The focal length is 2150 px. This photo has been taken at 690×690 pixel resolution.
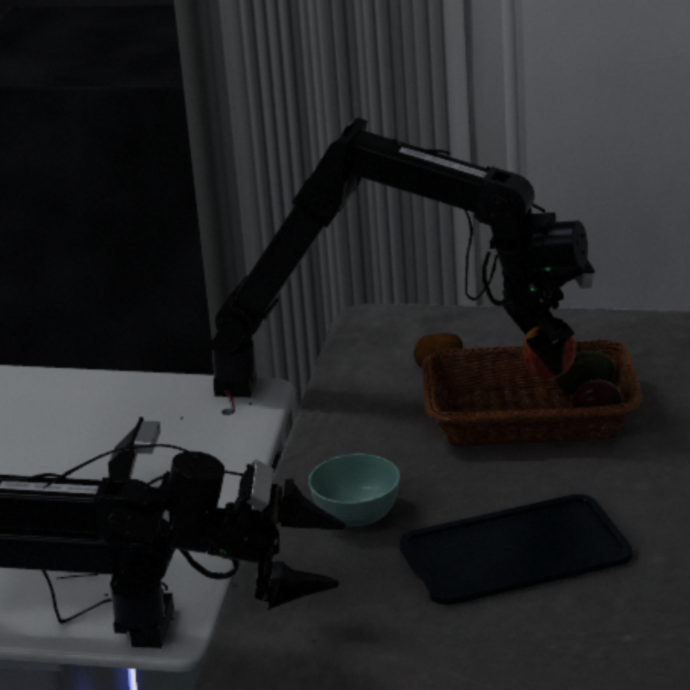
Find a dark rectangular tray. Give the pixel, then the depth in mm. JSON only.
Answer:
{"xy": [590, 539], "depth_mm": 2760}

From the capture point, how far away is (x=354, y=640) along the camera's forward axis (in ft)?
8.570

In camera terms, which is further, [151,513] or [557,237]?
[557,237]

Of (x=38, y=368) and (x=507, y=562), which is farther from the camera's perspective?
(x=38, y=368)

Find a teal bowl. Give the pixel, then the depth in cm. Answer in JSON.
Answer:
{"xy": [356, 504], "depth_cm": 277.5}

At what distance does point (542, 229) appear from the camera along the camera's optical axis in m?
2.845

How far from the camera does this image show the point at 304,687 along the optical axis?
2536mm

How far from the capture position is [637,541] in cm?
275.9

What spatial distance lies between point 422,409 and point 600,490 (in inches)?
13.14

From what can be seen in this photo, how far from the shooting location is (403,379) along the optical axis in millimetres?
3171

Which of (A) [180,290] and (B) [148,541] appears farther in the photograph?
(A) [180,290]

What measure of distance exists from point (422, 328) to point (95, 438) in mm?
558

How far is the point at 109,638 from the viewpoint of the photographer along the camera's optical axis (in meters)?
2.642

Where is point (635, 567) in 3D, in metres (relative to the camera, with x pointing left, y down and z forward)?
(-0.365, 0.279, 2.708)

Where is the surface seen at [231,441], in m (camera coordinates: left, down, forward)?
(0.161, 0.137, 3.036)

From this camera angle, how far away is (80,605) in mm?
2706

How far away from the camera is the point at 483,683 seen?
99.27 inches

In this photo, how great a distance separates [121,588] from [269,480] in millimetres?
229

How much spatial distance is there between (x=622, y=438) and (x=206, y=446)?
580 mm
